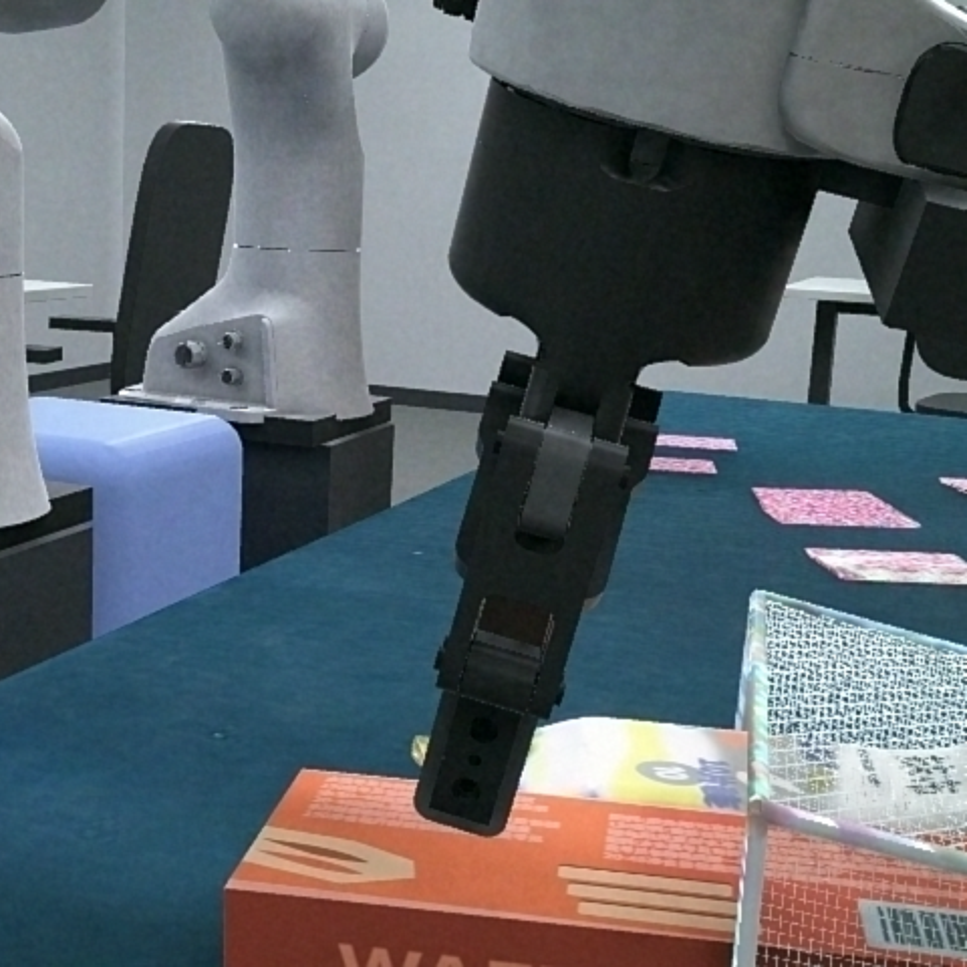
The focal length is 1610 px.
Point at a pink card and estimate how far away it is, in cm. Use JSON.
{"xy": [933, 573], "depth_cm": 93.7}
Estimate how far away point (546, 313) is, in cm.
33.7
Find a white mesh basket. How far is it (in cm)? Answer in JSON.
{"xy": [816, 826], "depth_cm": 36.2}
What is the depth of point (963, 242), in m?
0.305
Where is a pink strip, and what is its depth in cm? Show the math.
Location: (800, 512)
Edge pixels: (761, 505), (898, 510)
Span in pixels = sqrt((898 - 761)**2 + (510 - 505)**2) = 137 px
Physical span ~ 9.4 cm
Depth = focal length * physical span / span in pixels = 1610 * 9.4 / 137 = 110.5 cm
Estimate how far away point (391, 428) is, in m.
1.438
